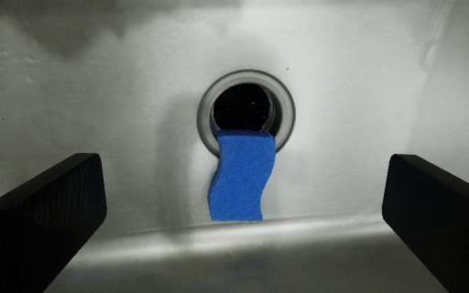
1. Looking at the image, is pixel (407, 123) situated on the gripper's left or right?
Right
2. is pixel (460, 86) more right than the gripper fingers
Yes
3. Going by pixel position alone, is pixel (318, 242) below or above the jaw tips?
Below
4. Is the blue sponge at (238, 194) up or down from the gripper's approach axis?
Down
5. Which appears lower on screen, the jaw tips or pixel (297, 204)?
Pixel (297, 204)
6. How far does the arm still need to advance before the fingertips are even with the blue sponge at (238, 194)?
22.6cm
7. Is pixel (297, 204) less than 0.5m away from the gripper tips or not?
Yes
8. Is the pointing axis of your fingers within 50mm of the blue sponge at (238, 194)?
No
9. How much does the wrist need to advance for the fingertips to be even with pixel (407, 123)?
26.4cm
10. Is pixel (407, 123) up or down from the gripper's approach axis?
Down
